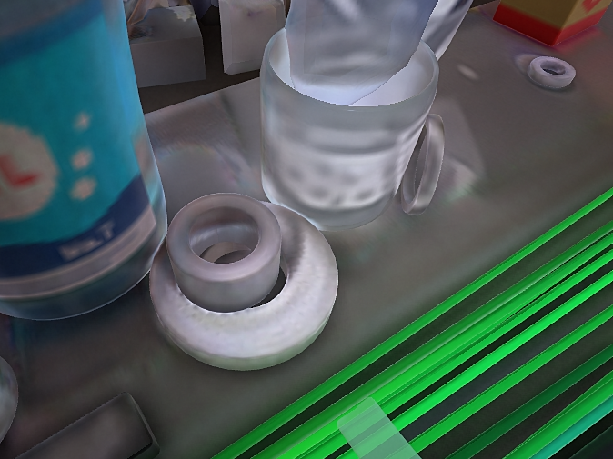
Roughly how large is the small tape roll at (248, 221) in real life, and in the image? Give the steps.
Physical size ≈ 6.1 cm
Edges: (224, 192), (224, 312)
Apparent size = 312 - 192 = 120 px
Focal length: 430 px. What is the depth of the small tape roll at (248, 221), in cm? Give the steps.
Distance = focal length × physical size / apparent size = 430 × 6.1 / 120 = 21.9 cm
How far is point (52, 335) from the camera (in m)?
0.223
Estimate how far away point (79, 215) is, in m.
0.175
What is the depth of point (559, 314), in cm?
22.6
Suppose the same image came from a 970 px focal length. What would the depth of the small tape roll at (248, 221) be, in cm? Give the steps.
Distance = focal length × physical size / apparent size = 970 × 6.1 / 120 = 49.3 cm
